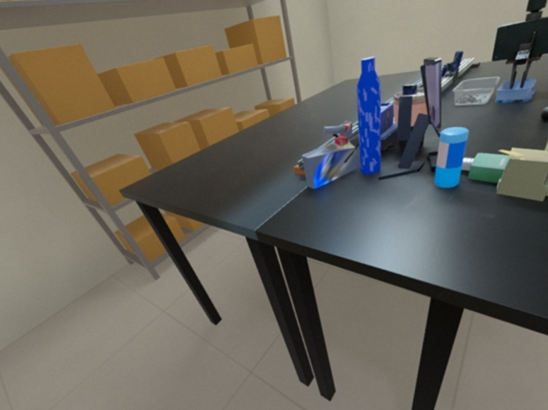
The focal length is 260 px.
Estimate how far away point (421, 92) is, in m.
0.611
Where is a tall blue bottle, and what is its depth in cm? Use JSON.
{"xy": [369, 99], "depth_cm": 49.6}
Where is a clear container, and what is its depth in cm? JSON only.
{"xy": [469, 92], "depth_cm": 80.8}
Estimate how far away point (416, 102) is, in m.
0.562
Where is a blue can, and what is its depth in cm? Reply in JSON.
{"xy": [445, 159], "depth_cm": 45.4}
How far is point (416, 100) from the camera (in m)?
0.560
